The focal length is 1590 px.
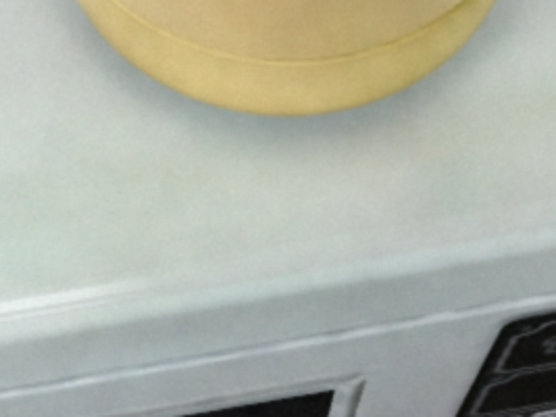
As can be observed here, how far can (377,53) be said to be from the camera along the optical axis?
293mm

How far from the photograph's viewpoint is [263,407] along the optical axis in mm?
386

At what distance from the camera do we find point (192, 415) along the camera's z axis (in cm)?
38.1

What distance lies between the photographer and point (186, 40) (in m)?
0.291

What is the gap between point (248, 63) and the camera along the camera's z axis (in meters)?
0.292

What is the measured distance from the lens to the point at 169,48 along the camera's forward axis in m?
0.297

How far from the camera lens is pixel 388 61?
30.0 centimetres
